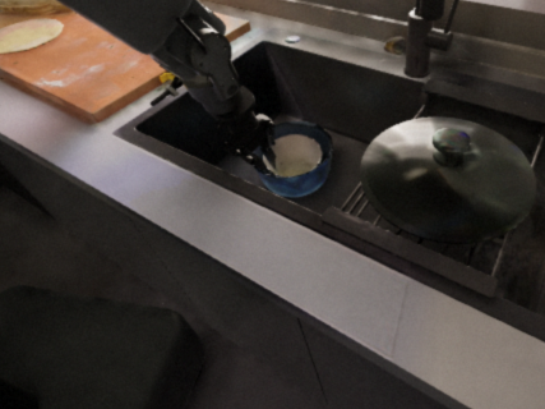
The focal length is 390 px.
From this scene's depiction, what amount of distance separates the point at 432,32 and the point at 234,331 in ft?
2.80

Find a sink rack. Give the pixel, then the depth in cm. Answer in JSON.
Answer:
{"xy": [377, 238], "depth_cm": 47.3}

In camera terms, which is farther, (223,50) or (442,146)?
(223,50)

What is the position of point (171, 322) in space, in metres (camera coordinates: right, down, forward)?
(-0.233, 0.290, 1.093)

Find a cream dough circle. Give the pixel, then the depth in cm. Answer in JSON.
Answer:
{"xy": [4, 40], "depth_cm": 100.1}

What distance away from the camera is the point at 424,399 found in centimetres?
54.4

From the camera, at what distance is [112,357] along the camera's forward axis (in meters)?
1.07

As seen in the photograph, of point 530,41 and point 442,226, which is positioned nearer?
point 442,226

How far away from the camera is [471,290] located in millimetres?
405

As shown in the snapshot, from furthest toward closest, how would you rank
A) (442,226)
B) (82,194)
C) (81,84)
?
(82,194) → (81,84) → (442,226)

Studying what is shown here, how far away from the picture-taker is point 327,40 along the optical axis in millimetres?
828

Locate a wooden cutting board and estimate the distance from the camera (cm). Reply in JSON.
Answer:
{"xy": [65, 78], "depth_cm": 84.4}

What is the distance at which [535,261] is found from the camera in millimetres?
604

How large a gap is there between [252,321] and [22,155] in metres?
0.69

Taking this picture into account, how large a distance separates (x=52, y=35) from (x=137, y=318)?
713 mm

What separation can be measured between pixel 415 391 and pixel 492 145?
370 mm

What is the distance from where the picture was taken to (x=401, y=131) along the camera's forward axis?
0.57 m

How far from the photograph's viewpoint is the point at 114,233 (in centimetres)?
108.3

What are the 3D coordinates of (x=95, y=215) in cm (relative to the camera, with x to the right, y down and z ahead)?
(-40.8, 1.7, 106.3)

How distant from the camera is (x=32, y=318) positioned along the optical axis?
1197 millimetres

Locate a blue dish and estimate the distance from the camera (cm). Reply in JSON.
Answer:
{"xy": [282, 129], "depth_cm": 84.5}
